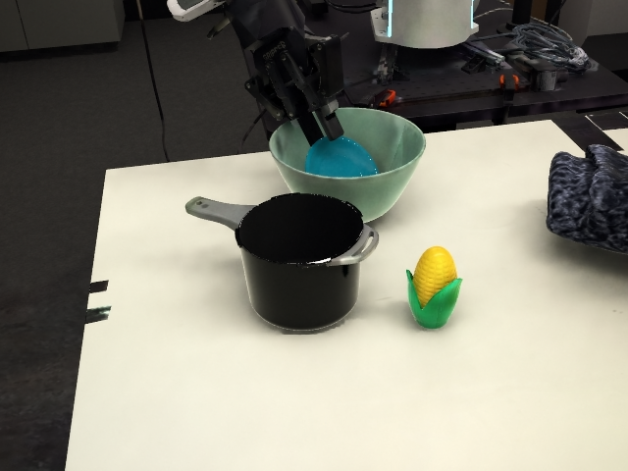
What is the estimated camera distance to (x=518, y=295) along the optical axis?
0.669 metres

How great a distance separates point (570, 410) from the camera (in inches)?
21.73

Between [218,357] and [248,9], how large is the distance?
1.143 feet

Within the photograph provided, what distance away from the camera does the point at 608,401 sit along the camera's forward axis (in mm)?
559

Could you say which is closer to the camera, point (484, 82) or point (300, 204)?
point (300, 204)

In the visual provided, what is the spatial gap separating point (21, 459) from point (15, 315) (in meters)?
0.504

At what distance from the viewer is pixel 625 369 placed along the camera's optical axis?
23.11 inches

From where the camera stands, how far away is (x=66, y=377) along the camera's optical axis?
65.60 inches

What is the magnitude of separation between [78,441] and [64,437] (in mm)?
1081

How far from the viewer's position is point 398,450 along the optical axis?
52.4cm

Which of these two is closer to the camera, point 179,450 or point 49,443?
point 179,450

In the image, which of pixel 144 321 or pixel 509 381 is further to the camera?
pixel 144 321

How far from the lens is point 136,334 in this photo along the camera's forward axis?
638mm

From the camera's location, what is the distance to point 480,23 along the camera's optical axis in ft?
4.877

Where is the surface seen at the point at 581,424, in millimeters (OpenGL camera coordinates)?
(202, -143, -541)

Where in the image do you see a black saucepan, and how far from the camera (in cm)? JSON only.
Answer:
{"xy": [295, 248], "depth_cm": 70.2}

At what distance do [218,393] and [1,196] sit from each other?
6.840ft

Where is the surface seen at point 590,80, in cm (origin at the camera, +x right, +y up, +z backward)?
(46.8, 26.2, -121.2)
